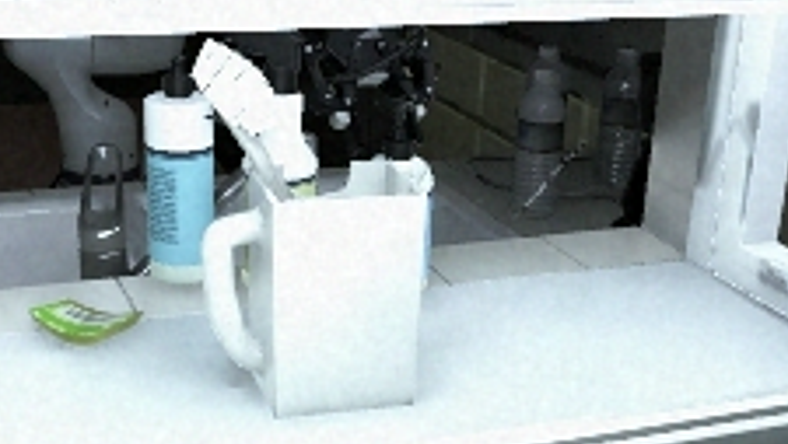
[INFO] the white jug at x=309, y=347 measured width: 6.4 inches
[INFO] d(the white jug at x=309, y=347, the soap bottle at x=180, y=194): 11.6 inches
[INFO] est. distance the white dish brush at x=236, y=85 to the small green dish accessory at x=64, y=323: 10.7 inches
